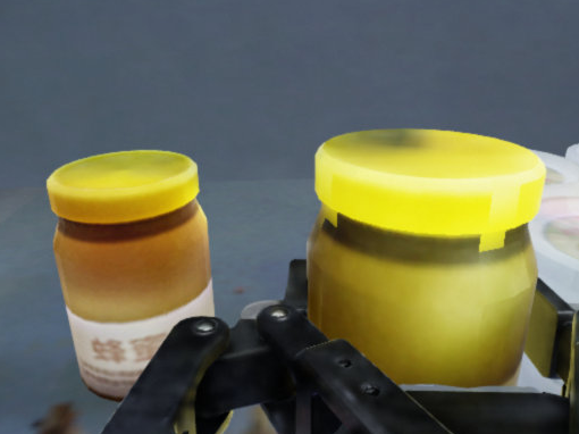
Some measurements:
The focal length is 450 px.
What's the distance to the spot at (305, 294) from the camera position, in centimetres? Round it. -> About 13cm.
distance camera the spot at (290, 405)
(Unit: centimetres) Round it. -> Approximately 12cm.
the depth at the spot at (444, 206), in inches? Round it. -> I'd estimate 4in.
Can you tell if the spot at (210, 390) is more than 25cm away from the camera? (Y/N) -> N
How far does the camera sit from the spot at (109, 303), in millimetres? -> 195mm.
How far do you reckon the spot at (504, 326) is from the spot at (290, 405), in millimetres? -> The distance is about 58mm.
